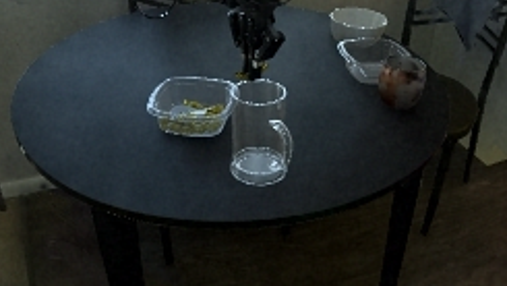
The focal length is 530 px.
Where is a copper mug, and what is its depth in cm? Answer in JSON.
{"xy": [400, 90], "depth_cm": 113.7}
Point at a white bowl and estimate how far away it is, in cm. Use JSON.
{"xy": [344, 32], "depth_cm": 140.3}
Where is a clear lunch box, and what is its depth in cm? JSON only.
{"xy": [168, 104], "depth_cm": 109.8}
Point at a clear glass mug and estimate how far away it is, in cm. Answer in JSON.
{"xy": [257, 146], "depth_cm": 86.9}
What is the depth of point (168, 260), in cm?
166.3
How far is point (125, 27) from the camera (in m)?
1.479
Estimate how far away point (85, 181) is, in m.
0.868
